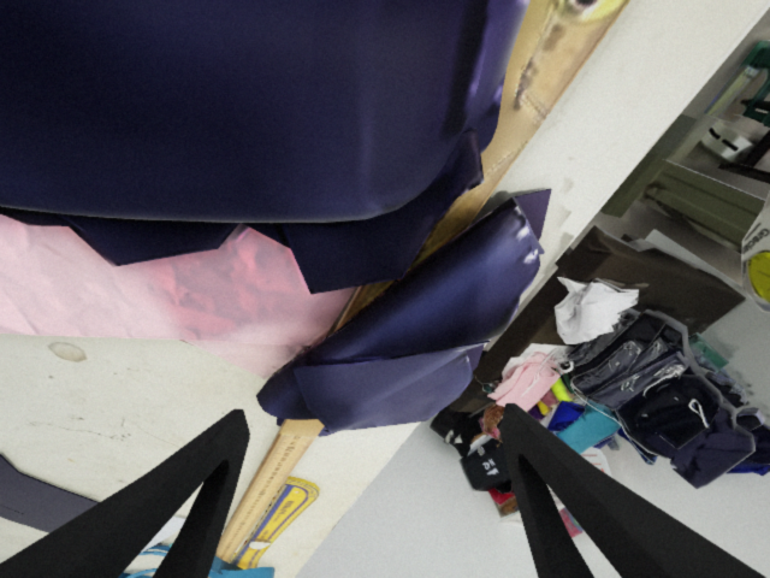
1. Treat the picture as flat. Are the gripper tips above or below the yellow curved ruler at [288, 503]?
In the picture, the gripper tips are above the yellow curved ruler at [288, 503].
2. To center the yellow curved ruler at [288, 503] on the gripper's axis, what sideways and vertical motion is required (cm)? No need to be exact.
The gripper should go 10 cm to the left and 27 cm down.
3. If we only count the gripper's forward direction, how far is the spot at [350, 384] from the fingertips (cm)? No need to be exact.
About 5 cm along the axis.
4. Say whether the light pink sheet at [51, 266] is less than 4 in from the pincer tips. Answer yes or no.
no
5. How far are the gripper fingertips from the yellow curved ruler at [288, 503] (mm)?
It measures 312 mm.
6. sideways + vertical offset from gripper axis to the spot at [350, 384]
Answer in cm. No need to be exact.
To center the spot at [350, 384] on the tool axis, the gripper moves 2 cm to the left and 4 cm down.
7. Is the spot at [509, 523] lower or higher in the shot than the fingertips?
The spot at [509, 523] is lower in the shot.
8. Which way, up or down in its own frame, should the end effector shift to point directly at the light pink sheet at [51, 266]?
Move up.
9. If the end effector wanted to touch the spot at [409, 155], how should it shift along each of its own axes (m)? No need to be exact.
The TCP reaches the spot at [409, 155] after a tool-frame translation of 0.01 m to the right, 0.08 m up and 0.02 m forward.
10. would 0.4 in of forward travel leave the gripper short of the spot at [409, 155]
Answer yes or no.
yes
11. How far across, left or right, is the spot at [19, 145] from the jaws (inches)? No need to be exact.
That's 4 in to the left.
